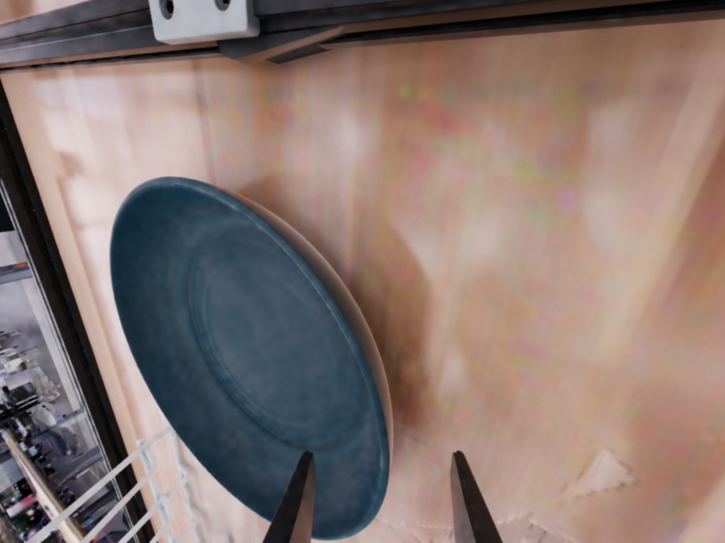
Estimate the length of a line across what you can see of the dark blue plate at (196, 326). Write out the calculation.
True span ≈ 18.3 cm
Edge pixels: (142, 182), (370, 523)
Span in pixels = √((370 - 142)² + (523 - 182)²) = 410 px
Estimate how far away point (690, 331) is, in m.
0.082
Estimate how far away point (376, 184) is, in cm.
11.4
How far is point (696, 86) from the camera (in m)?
0.068
